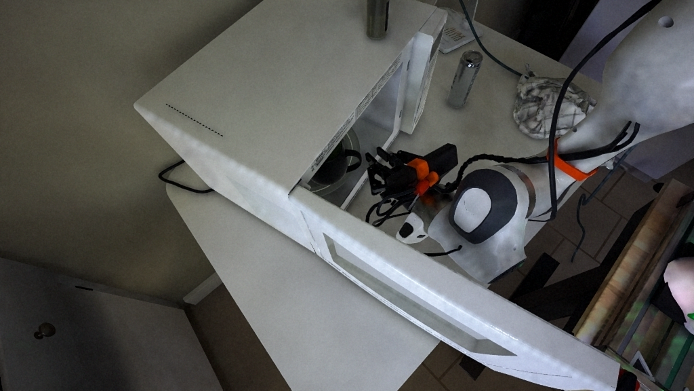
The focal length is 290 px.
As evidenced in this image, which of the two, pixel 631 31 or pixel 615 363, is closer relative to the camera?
pixel 631 31

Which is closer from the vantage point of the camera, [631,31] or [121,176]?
[631,31]

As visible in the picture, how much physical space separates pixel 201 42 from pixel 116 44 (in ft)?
0.54

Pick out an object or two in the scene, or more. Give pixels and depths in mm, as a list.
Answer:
- blue-grey cable [616, 166]: 816 mm
- silver can [466, 64]: 749 mm
- white microwave [254, 142]: 460 mm

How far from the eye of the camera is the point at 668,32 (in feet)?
0.77

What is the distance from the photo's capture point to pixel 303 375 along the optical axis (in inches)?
22.45

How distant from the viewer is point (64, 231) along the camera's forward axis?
2.391ft

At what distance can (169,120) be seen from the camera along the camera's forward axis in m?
0.49

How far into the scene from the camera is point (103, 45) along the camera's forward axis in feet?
1.80

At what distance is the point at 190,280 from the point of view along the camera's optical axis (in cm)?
125.4

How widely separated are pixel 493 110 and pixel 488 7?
3.468 feet

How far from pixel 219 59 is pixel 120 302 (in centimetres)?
85.6

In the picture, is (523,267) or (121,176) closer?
(121,176)

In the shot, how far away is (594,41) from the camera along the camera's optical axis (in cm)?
131.4

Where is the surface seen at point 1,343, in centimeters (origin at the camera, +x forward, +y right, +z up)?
(52.5, -63.2, -27.0)

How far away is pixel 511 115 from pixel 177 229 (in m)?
1.14

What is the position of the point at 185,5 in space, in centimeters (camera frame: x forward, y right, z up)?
(59.8, -33.7, 39.4)

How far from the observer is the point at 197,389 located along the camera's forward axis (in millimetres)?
980
